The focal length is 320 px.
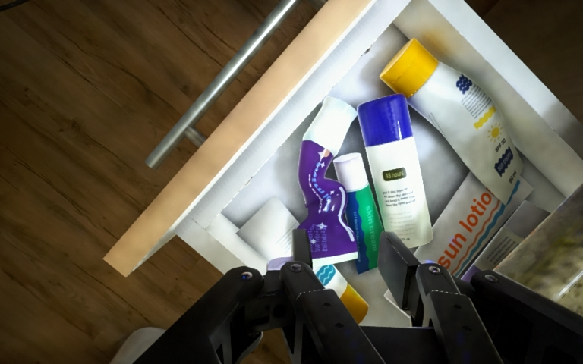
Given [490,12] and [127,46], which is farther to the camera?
[127,46]

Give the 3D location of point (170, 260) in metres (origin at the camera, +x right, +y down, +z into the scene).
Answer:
(-0.388, 0.252, 1.018)

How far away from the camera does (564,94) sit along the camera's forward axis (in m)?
0.309

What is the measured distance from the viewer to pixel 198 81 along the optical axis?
949 millimetres

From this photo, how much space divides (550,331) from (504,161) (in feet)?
0.656

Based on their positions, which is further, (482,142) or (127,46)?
(127,46)

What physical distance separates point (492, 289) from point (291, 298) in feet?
0.230

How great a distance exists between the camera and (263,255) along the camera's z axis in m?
0.260

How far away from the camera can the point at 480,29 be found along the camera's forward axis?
0.208 m

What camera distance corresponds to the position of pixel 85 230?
100.1cm

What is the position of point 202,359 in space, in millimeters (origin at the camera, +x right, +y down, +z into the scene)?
(-21, 43, 76)

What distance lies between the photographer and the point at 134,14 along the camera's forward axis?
36.29 inches

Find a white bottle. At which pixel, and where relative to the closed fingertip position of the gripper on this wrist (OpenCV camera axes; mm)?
(408,186), offset (61, -31, 69)

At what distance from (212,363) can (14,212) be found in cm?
124.7

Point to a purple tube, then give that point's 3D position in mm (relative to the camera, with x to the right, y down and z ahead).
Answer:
(319, 204), at (22, 17, 245)

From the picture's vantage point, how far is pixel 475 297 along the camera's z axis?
11.4cm

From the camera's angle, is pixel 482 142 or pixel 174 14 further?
pixel 174 14

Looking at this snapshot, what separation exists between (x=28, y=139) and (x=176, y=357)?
1.186 m

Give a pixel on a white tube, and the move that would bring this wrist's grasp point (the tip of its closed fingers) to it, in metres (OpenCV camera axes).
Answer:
(455,98), offset (0.095, -0.096, 0.067)

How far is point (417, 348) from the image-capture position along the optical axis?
0.086 metres
